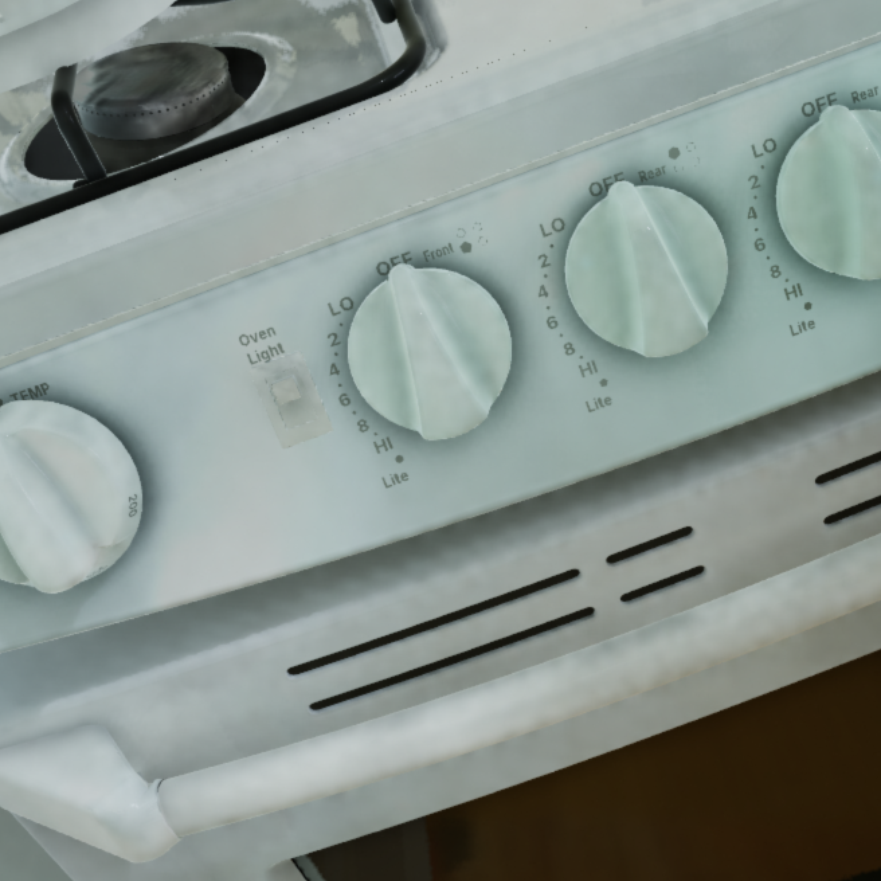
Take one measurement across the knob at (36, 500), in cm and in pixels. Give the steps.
Actual size ≈ 5.9 cm
Endpoints: (9, 582), (68, 405)
Size in the image = sqrt((68 - 9)^2 + (582 - 405)^2) = 187 px
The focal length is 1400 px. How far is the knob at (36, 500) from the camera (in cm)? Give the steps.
Depth = focal length * actual size / size in the image = 1400 * 5.9 / 187 = 44.2 cm
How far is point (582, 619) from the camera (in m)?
0.512
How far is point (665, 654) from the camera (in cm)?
46.0
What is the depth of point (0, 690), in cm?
50.9
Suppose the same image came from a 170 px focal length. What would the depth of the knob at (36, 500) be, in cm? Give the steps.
Depth = focal length * actual size / size in the image = 170 * 5.9 / 187 = 5.4 cm
